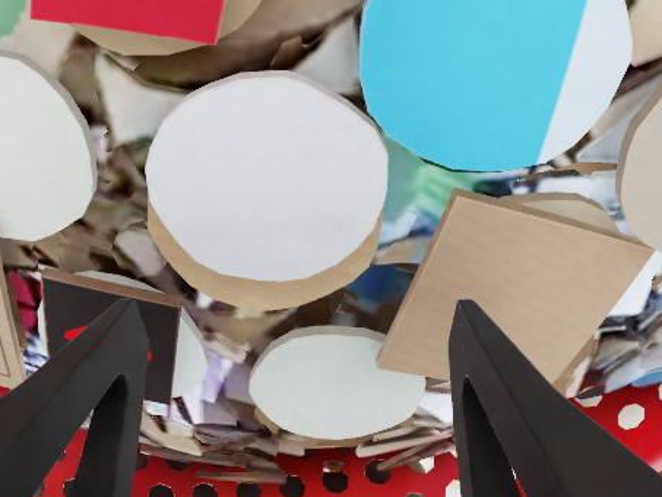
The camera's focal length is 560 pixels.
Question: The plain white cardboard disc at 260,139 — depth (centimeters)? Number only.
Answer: 11.3

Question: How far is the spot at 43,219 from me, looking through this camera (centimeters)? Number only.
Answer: 13.7

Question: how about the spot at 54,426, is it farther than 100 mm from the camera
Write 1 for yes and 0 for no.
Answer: 0

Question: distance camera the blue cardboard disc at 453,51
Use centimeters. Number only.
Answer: 9.9

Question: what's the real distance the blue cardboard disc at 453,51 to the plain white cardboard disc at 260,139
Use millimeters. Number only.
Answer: 43

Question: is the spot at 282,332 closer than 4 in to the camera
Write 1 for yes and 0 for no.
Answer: 0

